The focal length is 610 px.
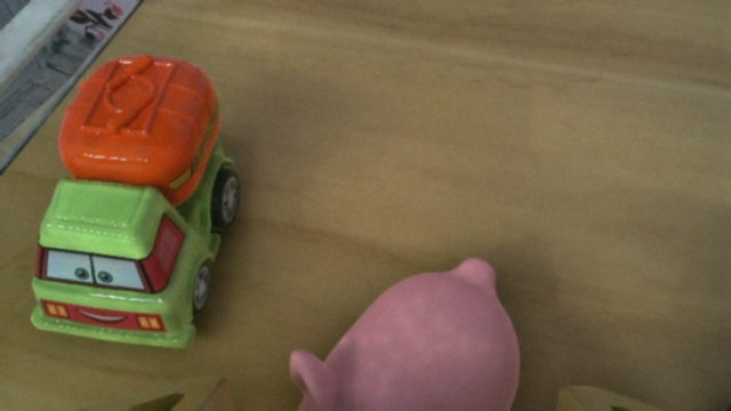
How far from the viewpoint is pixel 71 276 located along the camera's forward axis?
10.7 cm

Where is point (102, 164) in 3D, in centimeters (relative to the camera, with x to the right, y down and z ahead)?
(-4.6, -0.7, 10.6)

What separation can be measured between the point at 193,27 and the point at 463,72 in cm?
8.1

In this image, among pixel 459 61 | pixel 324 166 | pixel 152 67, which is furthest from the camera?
pixel 459 61

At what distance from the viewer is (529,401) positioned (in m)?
0.113

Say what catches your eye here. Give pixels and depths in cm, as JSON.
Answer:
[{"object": "toy truck", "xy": [101, 231], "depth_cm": 10.2}]

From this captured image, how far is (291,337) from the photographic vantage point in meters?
0.121

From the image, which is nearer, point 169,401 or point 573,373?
point 169,401

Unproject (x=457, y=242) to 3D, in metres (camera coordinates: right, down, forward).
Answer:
(0.020, 0.008, 0.135)

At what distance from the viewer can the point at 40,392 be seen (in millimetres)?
115

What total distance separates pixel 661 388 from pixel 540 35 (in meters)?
0.106

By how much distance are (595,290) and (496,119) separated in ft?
0.173

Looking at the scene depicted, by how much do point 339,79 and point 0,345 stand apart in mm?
102

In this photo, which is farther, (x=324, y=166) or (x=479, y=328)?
(x=324, y=166)

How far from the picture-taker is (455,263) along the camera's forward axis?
13.2 cm

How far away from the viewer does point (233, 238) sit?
13.6 centimetres

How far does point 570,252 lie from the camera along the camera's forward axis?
133 mm

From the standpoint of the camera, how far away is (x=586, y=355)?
0.119 m
